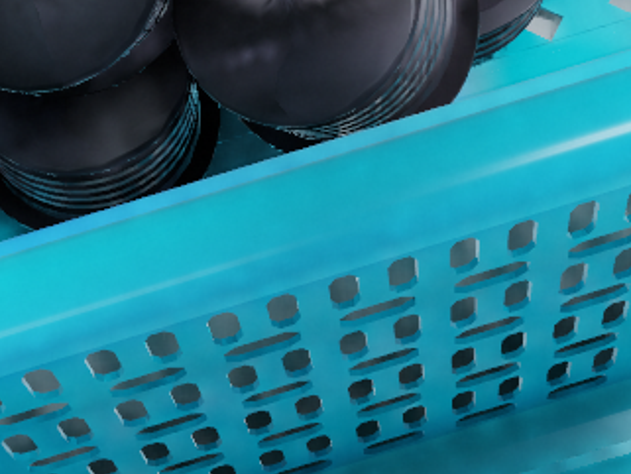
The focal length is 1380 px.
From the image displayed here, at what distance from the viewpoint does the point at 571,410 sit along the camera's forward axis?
0.620 feet

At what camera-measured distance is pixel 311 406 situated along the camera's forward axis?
0.654 feet

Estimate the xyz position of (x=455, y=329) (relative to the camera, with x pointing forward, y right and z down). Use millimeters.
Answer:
(157, 16, 10)

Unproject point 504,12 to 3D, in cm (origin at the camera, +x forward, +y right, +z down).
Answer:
(18.4, 2.5, -3.0)

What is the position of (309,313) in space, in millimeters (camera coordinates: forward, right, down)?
(143, -1, 8)

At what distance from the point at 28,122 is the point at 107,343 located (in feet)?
0.182

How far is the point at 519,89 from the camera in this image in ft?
0.465

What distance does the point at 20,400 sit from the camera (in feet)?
0.464

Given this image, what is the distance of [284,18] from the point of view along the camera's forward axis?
6.46 inches

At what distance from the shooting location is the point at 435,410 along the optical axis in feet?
0.581

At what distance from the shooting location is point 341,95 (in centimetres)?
16.3

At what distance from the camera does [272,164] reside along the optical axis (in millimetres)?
141

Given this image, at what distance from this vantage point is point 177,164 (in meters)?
0.200
